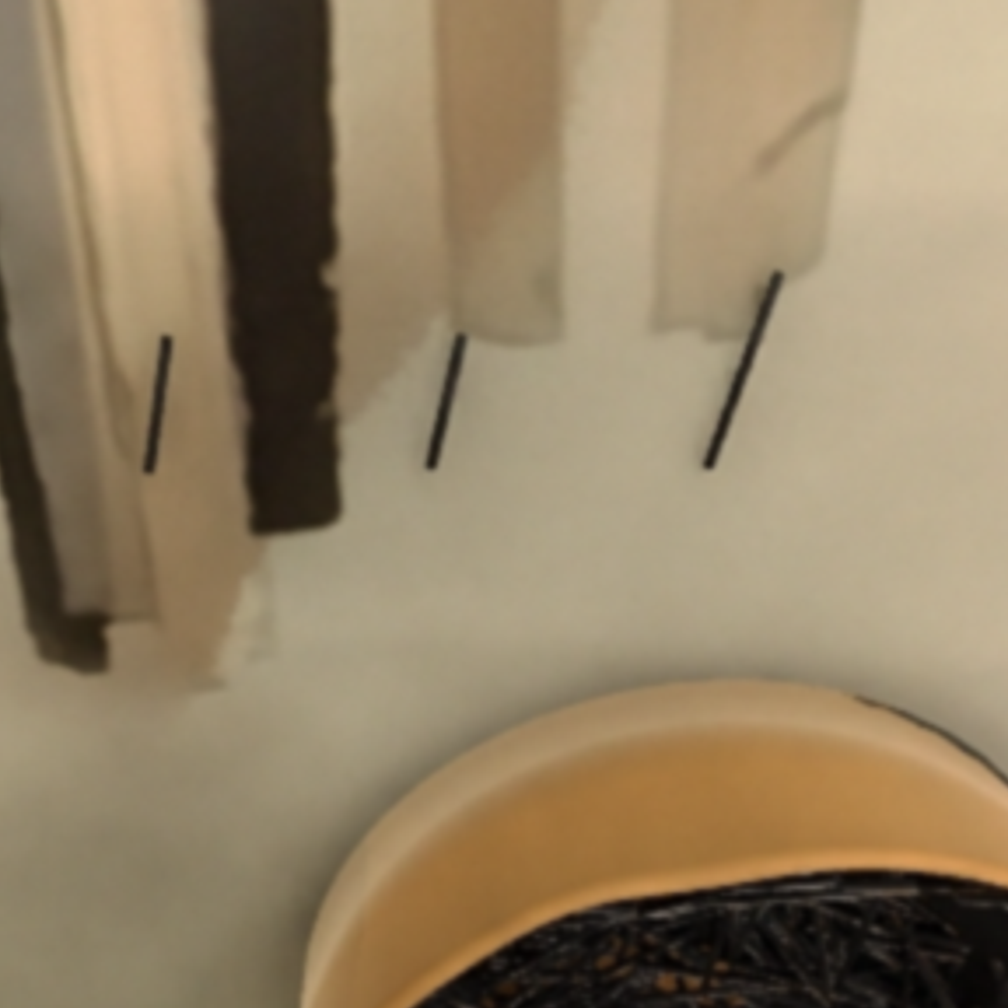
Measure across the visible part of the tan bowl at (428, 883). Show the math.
Actual size ≈ 10.5 cm
Edge pixels: (305, 975), (964, 752)
Size in pixels = sqrt((964 - 305)^2 + (975 - 752)^2) = 696 px
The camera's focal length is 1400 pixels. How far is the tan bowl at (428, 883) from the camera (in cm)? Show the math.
Distance from the camera = focal length * actual size / size in pixels = 1400 * 10.5 / 696 = 21.1 cm
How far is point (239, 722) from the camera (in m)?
0.218
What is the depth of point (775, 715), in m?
0.206
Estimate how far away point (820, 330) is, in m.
0.188
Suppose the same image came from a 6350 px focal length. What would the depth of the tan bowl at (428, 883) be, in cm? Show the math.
Distance from the camera = focal length * actual size / size in pixels = 6350 * 10.5 / 696 = 95.8 cm
